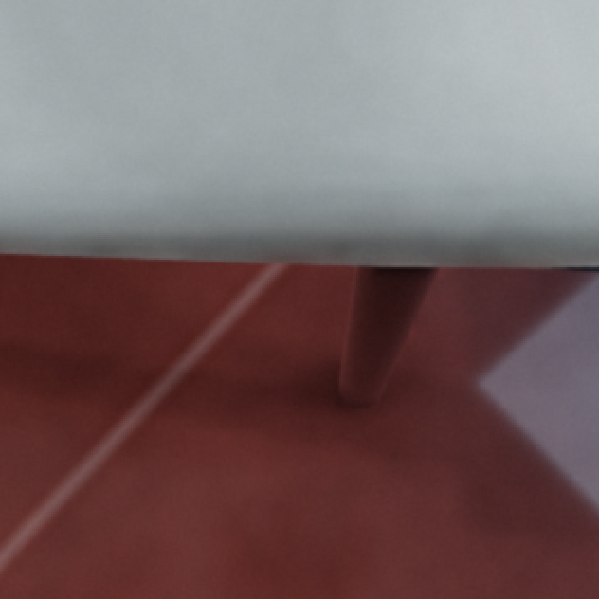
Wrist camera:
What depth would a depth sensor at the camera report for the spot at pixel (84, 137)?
9.8 cm.
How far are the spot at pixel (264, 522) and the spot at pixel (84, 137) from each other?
41.0 cm.
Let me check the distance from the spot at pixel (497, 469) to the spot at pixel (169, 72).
42.6 cm.
